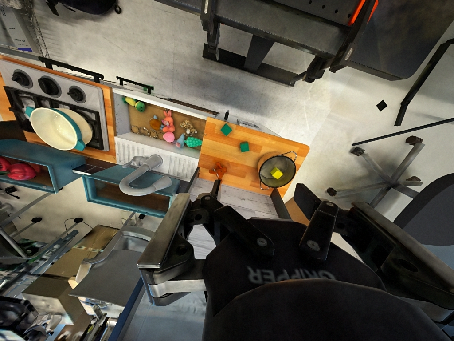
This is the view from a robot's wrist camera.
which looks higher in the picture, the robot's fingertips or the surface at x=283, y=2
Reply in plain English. The surface at x=283, y=2 is higher in the picture.
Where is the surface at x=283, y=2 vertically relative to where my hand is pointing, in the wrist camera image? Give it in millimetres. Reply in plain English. 266 millimeters up in the wrist view.
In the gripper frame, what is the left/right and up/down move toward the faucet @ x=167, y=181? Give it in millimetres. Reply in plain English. The sideways and vertical offset from the gripper's axis to the faucet @ x=167, y=181 is 228 millimeters to the left and 106 millimeters down.
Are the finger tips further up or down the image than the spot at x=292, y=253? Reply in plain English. The finger tips are further up in the image.
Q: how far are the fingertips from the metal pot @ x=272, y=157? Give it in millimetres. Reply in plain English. 312 millimeters from the fingertips.
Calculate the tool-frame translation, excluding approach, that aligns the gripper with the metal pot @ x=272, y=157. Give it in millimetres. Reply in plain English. The in-plane displacement from the gripper axis to the metal pot @ x=272, y=157 amounts to 105 millimeters to the right and 48 millimeters down.
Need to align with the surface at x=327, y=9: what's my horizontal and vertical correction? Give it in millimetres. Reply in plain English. Needs 135 millimeters to the right and 256 millimeters up to point at the surface at x=327, y=9.
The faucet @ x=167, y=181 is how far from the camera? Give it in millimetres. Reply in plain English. I'd estimate 409 millimeters.
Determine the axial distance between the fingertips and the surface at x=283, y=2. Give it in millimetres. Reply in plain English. Something like 183 millimeters.
